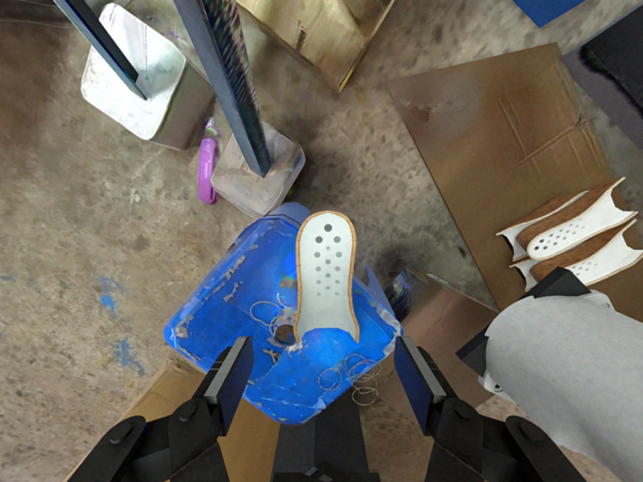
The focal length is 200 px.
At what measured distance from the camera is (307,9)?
32.8cm

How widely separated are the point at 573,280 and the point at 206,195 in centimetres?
59.0

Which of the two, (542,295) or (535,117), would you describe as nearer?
(542,295)

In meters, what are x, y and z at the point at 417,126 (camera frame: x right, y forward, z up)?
(0.188, 0.386, 0.225)

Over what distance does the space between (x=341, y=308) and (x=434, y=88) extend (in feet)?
1.432

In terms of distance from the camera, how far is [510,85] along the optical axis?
369 mm

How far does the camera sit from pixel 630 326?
0.198m

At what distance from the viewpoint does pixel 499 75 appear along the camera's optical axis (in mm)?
366

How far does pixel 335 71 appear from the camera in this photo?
1.145 ft

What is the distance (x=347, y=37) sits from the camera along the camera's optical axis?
0.337 meters

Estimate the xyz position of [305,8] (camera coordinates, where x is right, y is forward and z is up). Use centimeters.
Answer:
(-2.7, 32.8, 38.8)

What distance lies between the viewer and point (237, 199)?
34.9 cm

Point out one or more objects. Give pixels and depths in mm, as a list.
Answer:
- flat brown cardboard sheet [502, 139]: 391 mm

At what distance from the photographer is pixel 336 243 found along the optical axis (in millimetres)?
197

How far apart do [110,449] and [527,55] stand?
66.8 centimetres

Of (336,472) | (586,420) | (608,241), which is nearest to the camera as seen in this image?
(586,420)

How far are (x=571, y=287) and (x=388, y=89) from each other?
1.348 feet

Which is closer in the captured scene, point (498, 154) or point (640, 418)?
point (640, 418)
